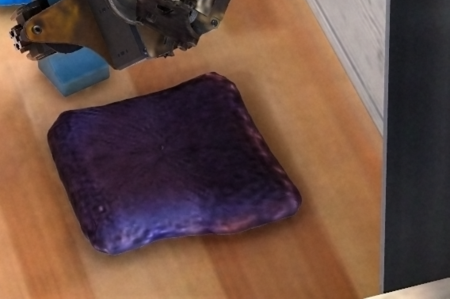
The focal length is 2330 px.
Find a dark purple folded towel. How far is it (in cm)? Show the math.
Position in the image: (211, 145)
Edges: (66, 194), (265, 141)
Size in the image = sqrt((265 - 66)^2 + (194 - 141)^2) = 206 px
Real size: about 10.7 cm
Distance = focal length * real size / size in the image = 2330 * 10.7 / 206 = 121.0 cm
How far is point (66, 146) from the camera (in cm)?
121.3
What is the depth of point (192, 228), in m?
1.18
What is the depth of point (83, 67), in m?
1.27
